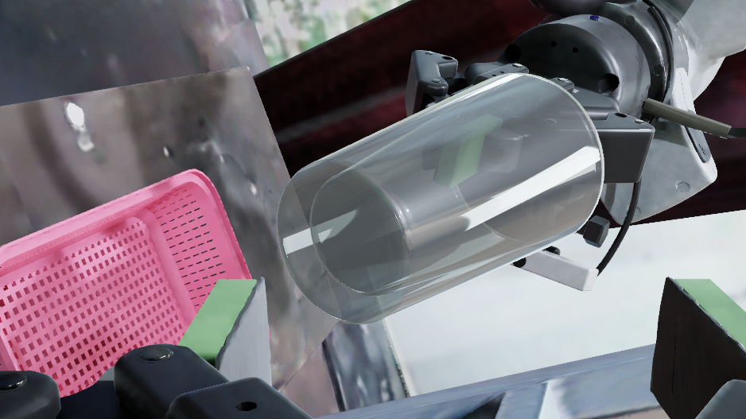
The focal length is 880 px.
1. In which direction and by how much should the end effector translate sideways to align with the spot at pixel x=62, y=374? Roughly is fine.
20cm left.
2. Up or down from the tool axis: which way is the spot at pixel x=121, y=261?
Down.
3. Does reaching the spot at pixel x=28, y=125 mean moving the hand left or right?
Left.
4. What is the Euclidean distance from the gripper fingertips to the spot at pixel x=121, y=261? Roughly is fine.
Around 44cm.
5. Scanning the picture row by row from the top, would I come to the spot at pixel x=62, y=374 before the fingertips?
No.
